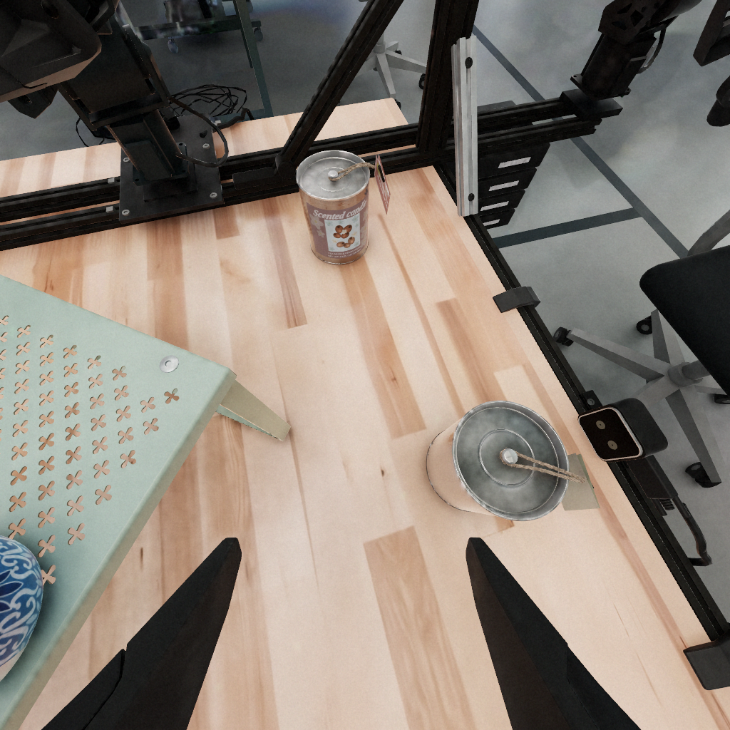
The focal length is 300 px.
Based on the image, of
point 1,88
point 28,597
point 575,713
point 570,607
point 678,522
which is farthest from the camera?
point 678,522

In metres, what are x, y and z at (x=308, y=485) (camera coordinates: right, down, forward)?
(-0.052, 0.111, 0.271)

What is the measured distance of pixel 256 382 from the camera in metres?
0.311

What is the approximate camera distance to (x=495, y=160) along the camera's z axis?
0.468 m

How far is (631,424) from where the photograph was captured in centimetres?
23.9

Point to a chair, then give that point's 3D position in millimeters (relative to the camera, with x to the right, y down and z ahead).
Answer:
(681, 298), at (718, -151, 674)

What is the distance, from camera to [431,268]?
1.217 ft

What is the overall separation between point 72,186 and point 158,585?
50.0cm

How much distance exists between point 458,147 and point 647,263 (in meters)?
1.617

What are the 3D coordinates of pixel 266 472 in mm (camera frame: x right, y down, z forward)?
(-91, 100, 276)

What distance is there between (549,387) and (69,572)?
37.0 cm

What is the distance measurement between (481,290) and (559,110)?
0.403 metres

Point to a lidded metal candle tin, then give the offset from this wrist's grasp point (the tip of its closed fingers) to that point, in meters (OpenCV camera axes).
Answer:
(339, 246), offset (-0.025, -0.203, 0.237)

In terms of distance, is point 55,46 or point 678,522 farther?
point 678,522

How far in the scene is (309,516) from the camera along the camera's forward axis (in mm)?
262

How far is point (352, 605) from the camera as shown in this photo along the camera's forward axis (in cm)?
23.7

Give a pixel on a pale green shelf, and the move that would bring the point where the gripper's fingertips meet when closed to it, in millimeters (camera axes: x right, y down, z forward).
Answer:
(105, 527), offset (-104, 2, 18)

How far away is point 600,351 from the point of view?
110.5cm

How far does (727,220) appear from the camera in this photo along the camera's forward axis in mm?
723

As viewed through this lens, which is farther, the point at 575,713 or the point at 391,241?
the point at 391,241
